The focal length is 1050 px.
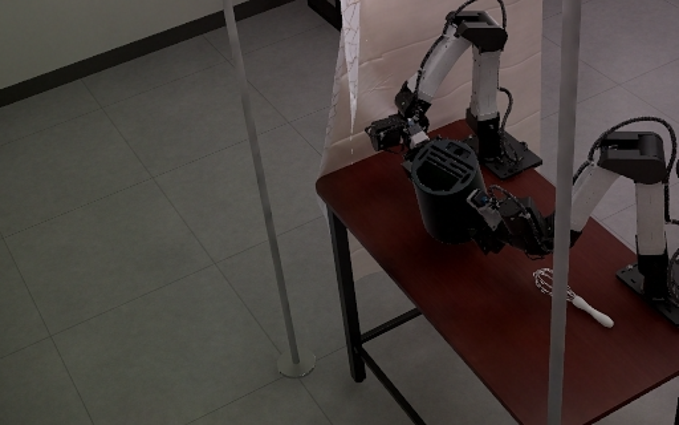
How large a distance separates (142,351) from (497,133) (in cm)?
141.9

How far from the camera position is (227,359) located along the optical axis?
3.29 metres

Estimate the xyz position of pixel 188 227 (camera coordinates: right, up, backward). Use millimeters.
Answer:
(-548, -56, -3805)

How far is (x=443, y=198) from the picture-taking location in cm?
227.5

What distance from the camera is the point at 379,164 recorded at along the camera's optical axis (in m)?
2.76

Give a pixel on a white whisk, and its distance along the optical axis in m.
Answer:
[600, 318], 2.236 m

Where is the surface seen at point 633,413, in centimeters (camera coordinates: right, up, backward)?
(83.4, -57.0, -296.6)

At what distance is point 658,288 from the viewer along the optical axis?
7.320 feet

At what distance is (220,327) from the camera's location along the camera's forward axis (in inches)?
133.82

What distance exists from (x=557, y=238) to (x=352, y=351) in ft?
5.38

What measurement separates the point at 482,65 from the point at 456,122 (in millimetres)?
379

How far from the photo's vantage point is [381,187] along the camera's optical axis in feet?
8.80

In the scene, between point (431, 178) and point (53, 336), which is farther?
point (53, 336)

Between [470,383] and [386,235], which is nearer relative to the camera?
[386,235]

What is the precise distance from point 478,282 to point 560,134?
3.435 ft

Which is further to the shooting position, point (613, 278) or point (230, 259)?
point (230, 259)

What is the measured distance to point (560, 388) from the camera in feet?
5.54

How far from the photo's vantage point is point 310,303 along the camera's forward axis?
344.0 cm
